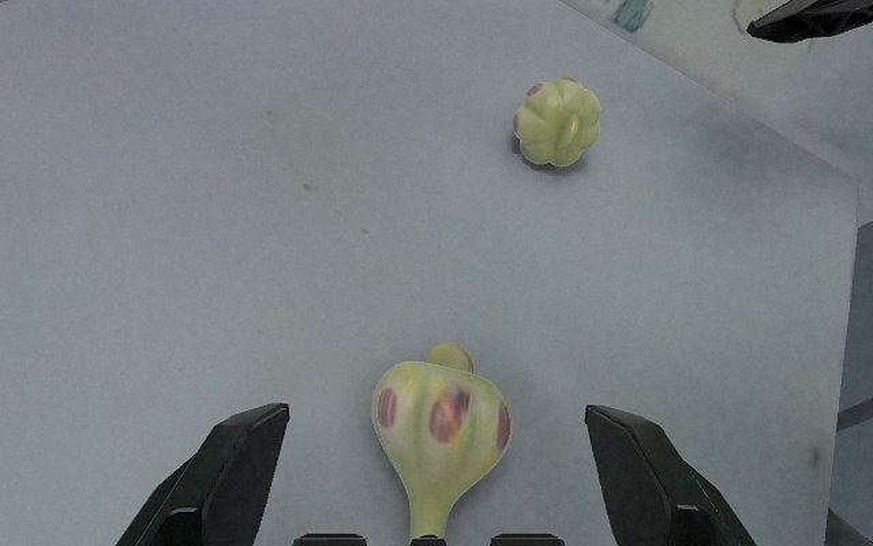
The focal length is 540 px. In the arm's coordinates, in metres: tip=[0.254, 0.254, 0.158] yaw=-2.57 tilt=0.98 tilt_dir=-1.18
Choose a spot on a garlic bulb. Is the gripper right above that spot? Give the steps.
Garlic bulb: at (434, 426)
Spot straight below the gripper: (373, 497)
Offset right in the image: about 0.013 m
Offset up in the image: about 0.013 m
Image right, in the arm's axes = (cos(yaw), sin(yaw)) = (cos(-2.57), sin(-2.57)) = (-0.841, -0.541)
Image up, in the arm's axes = (-sin(yaw), cos(yaw)) = (0.541, -0.841)
Move = offset right * image right + offset up * image up = 0.013 * (-0.841, -0.541) + 0.013 * (0.541, -0.841) = (-0.004, -0.018) m
Target = tip + move = (0.254, 0.254) + (-0.004, -0.018) = (0.250, 0.236) m
Distance to move = sqrt((-0.004)^2 + (-0.018)^2) = 0.018 m
Lined up (within 0.02 m)? 0.018 < 0.02, so yes
